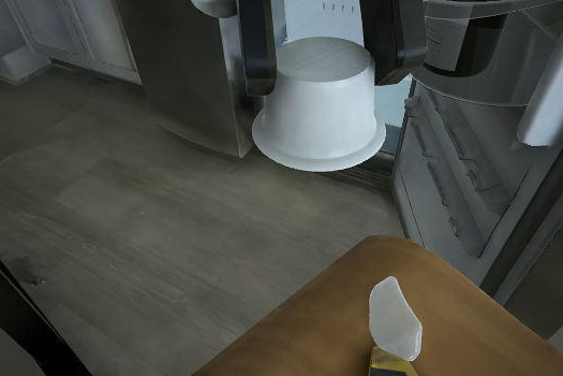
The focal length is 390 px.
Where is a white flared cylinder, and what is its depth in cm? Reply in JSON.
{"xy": [313, 106], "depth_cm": 9.4}
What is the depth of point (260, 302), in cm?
92.6
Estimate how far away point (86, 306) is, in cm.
94.8
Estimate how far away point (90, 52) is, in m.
1.524
